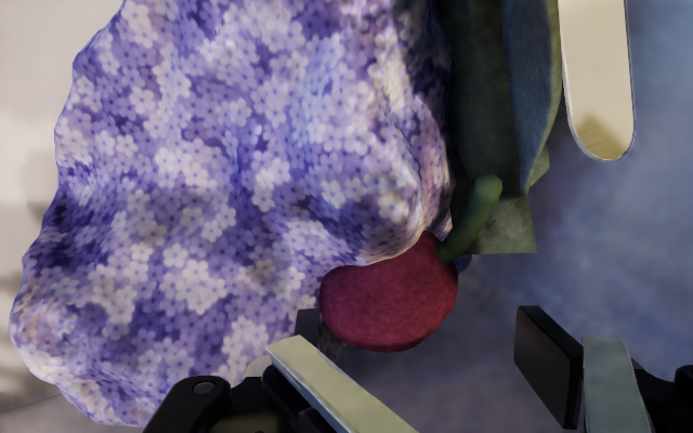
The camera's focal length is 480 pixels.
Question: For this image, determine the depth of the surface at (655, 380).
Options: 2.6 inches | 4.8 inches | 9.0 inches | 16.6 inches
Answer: 4.8 inches

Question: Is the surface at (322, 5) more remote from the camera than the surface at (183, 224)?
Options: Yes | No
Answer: No

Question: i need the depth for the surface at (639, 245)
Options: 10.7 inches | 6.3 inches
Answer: 6.3 inches

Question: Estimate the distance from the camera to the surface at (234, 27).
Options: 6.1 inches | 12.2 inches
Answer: 6.1 inches

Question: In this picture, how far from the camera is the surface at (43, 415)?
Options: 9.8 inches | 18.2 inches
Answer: 9.8 inches

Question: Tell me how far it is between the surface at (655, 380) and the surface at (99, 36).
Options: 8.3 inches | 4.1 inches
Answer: 8.3 inches

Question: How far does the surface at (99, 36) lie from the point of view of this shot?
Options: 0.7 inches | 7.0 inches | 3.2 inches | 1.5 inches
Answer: 7.0 inches

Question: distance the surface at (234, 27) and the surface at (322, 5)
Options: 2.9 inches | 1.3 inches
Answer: 1.3 inches

